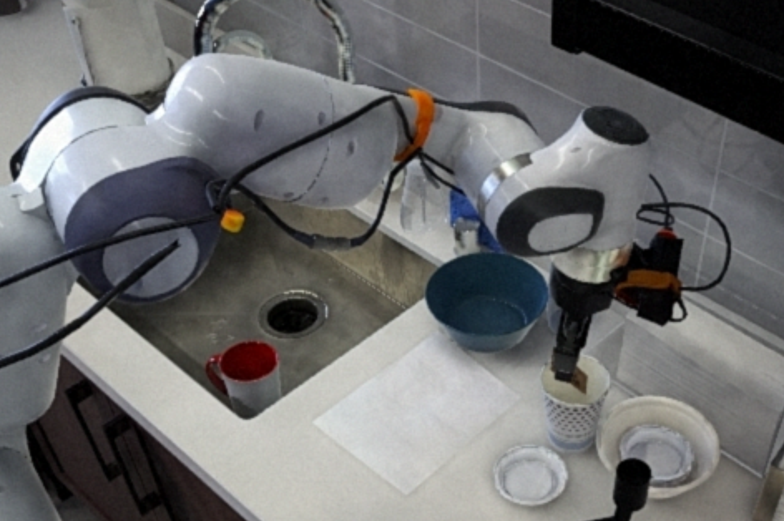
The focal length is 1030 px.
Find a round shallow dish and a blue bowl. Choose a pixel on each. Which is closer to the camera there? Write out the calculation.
Round shallow dish: pixel (648, 443), depth: about 133.3 cm
Blue bowl: pixel (490, 321), depth: about 151.3 cm
Comparison: 133.3 < 151.3
Closer to the camera: round shallow dish
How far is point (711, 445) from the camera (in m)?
1.294
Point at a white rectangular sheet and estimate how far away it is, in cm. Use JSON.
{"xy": [455, 409], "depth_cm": 139.5}
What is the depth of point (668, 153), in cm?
130.5
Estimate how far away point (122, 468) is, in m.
1.567
